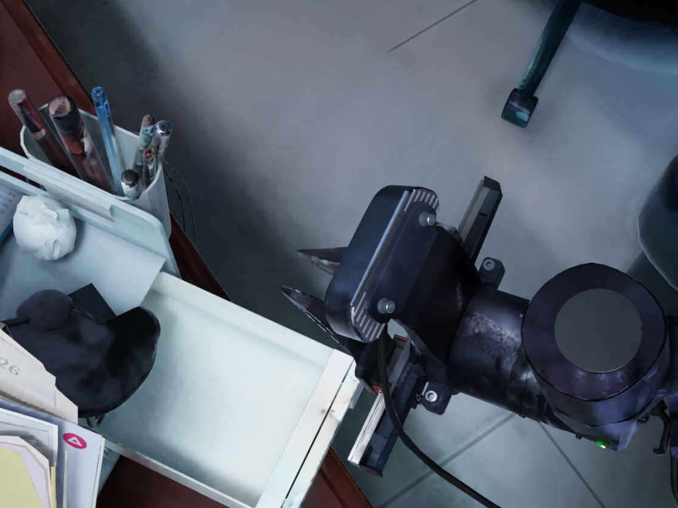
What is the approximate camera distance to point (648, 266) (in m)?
1.43

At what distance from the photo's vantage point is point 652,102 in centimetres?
173.9

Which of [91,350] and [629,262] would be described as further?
[629,262]

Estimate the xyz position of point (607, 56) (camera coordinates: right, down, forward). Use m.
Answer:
(0.445, -0.329, 1.769)

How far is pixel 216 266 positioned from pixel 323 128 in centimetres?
29.0

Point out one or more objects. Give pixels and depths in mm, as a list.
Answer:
- blue pen [103, 103]: 602 mm
- crumpled tissue [52, 230]: 627 mm
- grey pen [132, 190]: 603 mm

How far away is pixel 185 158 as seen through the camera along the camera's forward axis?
1.69 m

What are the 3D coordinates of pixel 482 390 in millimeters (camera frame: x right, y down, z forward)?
(72, 69, 533)

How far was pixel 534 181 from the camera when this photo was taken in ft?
5.53

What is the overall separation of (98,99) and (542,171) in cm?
118.8

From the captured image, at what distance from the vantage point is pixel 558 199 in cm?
167.4

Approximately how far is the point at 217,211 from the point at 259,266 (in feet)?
0.38

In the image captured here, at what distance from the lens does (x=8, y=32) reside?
0.87 metres

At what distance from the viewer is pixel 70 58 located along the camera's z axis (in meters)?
1.75

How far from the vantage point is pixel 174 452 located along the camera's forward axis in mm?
682

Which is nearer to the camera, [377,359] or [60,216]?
[377,359]

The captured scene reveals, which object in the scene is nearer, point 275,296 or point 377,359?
point 377,359

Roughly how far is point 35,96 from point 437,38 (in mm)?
1036
